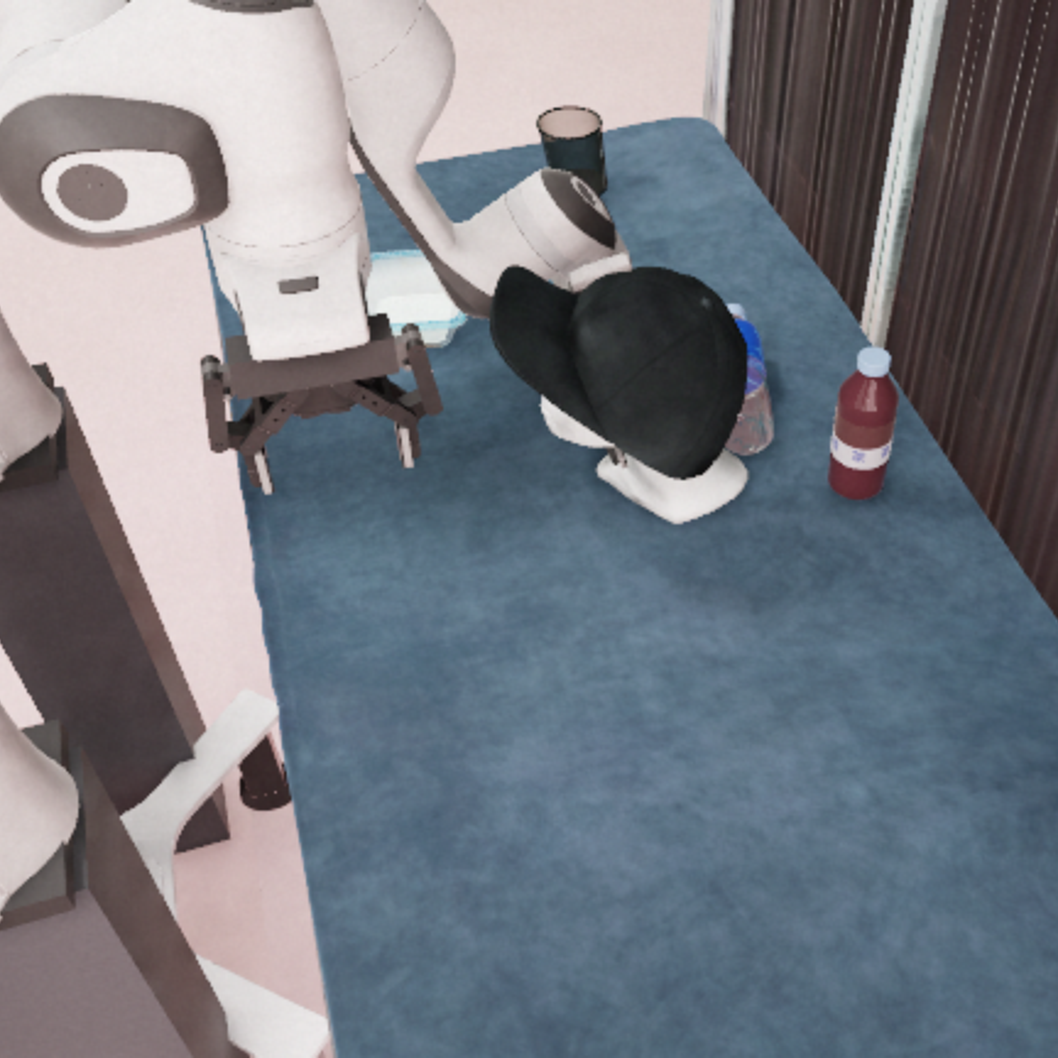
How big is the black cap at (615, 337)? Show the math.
Actual span: about 24.7 cm
Opposite edges: (506, 269), (739, 414)
Span in the image = sqrt((739 - 506)^2 + (414 - 269)^2) = 274 px
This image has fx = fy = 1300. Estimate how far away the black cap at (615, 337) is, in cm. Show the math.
Depth = focal length * actual span / span in the image = 1300 * 24.7 / 274 = 117.2 cm
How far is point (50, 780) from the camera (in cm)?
100.5
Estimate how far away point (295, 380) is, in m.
0.729
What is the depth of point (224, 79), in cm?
63.9
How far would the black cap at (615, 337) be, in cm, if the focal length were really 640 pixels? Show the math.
Depth = focal length * actual span / span in the image = 640 * 24.7 / 274 = 57.7 cm
